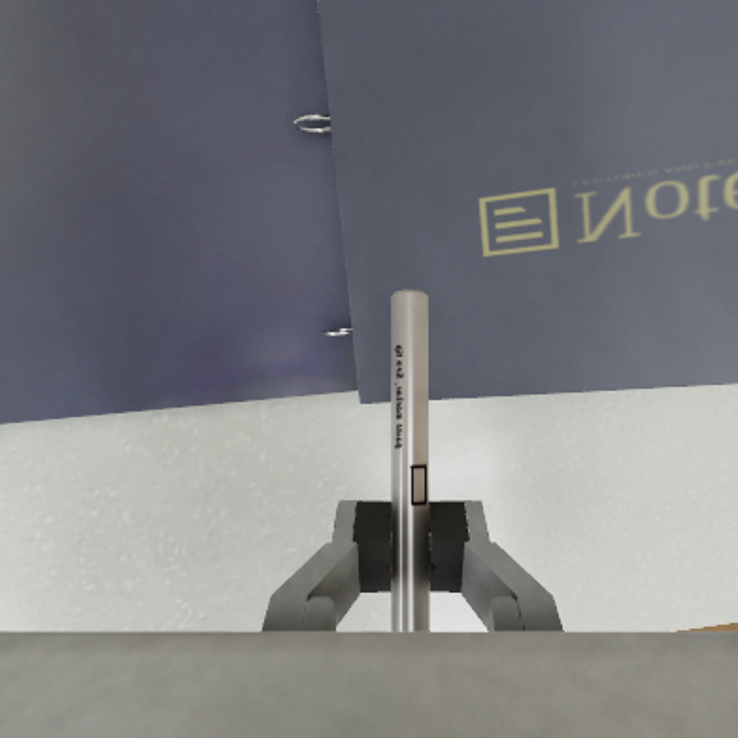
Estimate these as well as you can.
What depth would a depth sensor at the camera report for pixel [408, 614], in centimeters?
Answer: 13.9 cm
How far would I have to move to get from pixel [274, 378] to the pen at [402, 595] in a straight line, in centimeters?
Answer: 19.4 cm
Pixel [701, 97] or the pen at [402, 595], farther from camera?
Answer: Pixel [701, 97]
distance pixel [701, 97] and pixel [233, 336]
(Unit: centimeters)
Answer: 25.3 cm
